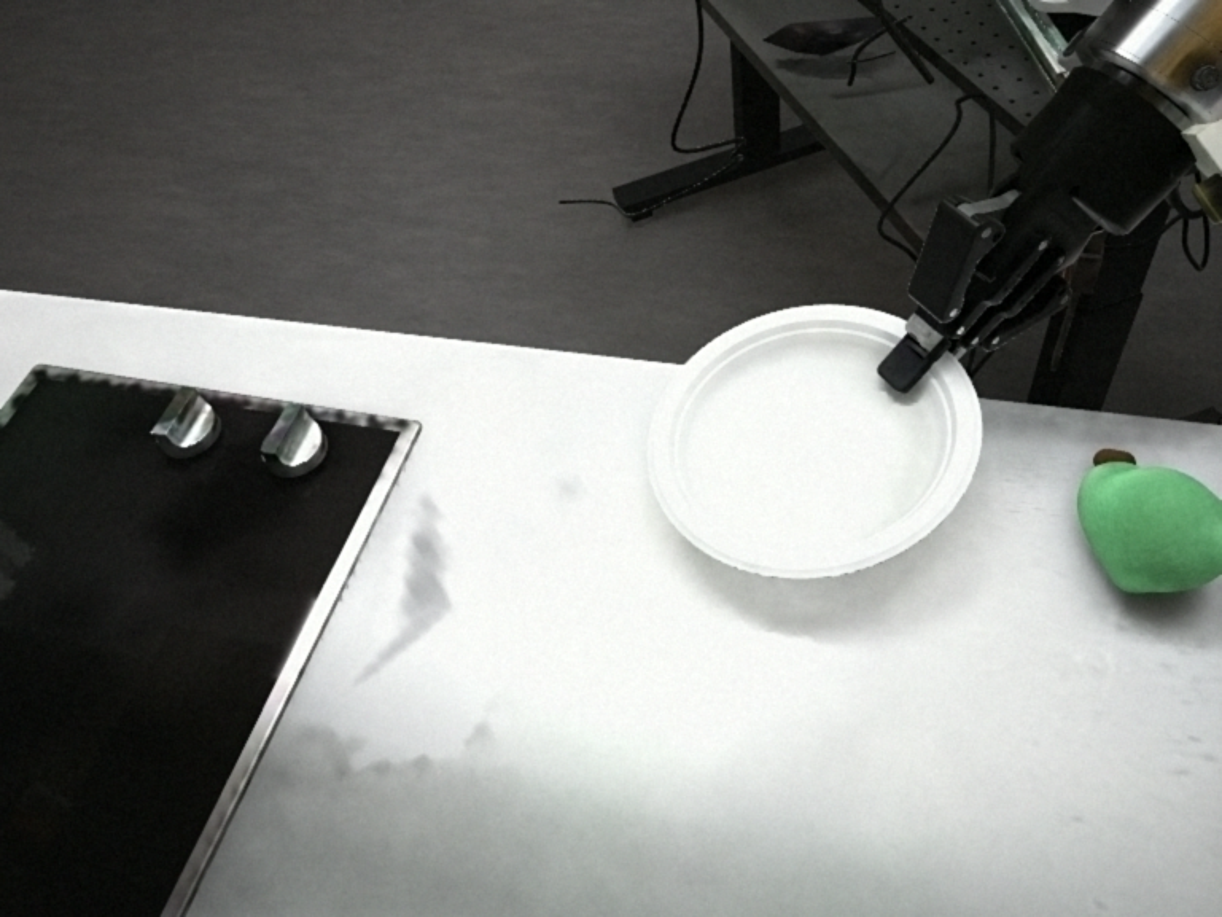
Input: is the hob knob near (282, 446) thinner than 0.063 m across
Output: yes
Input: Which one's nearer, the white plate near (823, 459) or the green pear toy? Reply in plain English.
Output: The green pear toy is closer.
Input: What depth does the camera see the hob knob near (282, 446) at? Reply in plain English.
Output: Close to 0.607 m.
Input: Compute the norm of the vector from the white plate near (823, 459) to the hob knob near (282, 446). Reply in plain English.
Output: Close to 0.317 m.
